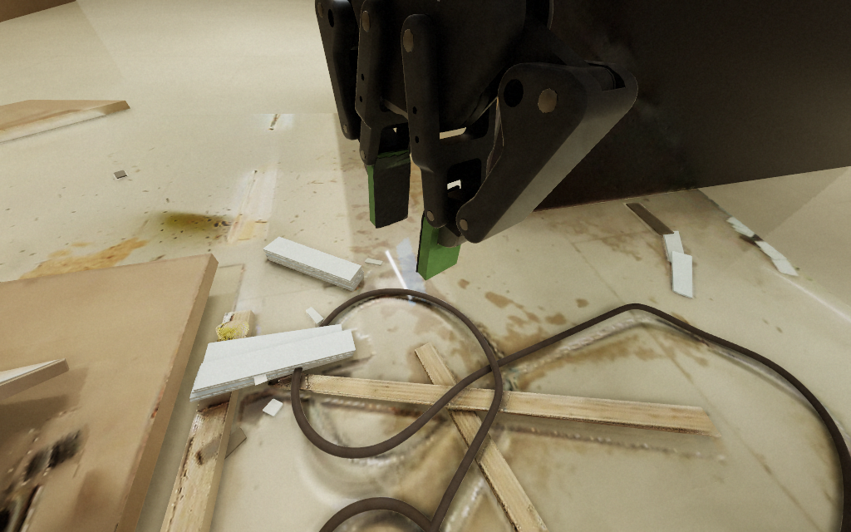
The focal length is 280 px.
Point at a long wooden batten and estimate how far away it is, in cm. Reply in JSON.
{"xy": [669, 417], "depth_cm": 25.7}
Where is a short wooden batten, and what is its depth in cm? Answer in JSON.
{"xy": [505, 485], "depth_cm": 22.6}
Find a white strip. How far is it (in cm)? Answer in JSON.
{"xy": [242, 344], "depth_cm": 27.7}
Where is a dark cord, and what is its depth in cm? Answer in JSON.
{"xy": [497, 376], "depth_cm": 26.9}
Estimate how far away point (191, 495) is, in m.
0.206
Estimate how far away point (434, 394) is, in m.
0.265
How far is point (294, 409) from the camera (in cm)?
24.0
